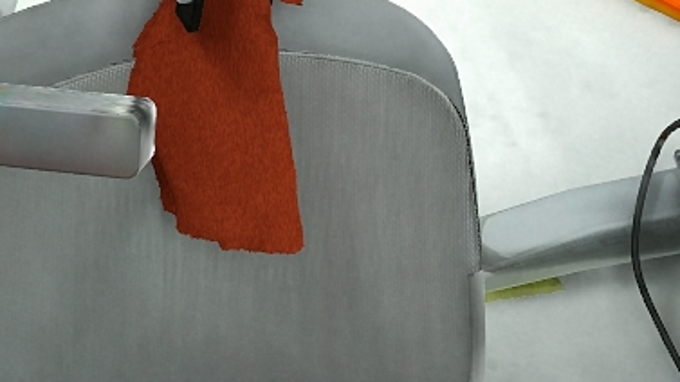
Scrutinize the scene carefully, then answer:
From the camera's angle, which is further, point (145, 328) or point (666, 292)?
point (666, 292)

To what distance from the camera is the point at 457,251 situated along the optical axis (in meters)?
2.286

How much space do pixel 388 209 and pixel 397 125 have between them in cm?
6.3

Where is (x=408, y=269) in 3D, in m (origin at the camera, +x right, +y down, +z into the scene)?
(0.046, 0.052, 2.295)

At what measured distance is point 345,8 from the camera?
2226 mm

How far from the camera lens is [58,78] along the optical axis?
2.163 m

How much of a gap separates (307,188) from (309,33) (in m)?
0.109

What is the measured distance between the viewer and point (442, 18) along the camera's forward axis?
3533 millimetres

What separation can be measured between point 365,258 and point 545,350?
0.990m

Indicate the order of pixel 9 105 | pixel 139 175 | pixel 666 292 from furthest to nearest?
1. pixel 666 292
2. pixel 139 175
3. pixel 9 105

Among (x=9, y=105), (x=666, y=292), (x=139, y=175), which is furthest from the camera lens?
(x=666, y=292)

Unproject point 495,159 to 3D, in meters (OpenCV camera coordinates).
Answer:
(0.154, -0.031, 3.414)

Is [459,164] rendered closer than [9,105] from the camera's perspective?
No

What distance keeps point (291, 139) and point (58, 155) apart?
73.7cm

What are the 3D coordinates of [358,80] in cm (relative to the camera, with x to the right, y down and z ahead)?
(1.2, -7.2, 223.1)

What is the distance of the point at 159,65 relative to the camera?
7.146 ft

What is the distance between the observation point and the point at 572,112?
3477mm

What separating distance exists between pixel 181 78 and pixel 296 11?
97mm

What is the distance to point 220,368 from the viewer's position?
2333 mm

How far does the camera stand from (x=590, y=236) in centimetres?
328.6

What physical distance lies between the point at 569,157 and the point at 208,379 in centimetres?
115.4

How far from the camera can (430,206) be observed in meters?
2.271
